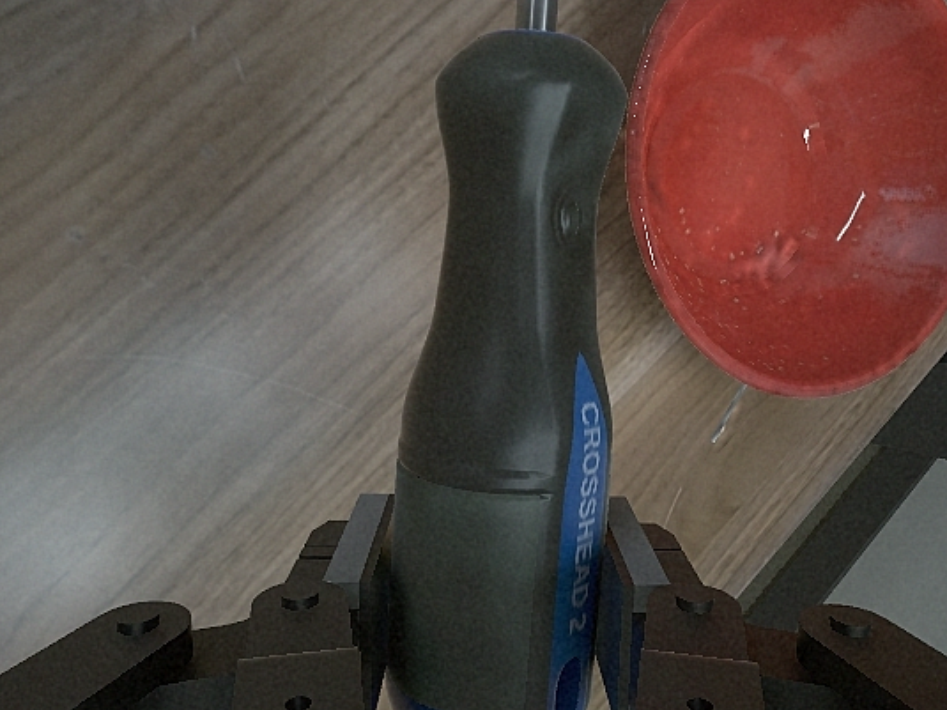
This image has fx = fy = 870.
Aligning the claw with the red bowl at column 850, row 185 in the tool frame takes 0.149 m to the right and 0.060 m up.
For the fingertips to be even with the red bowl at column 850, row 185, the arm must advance 0.224 m.
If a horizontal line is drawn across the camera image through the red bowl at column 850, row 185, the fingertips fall below it.
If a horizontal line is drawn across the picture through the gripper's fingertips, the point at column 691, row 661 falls below it.
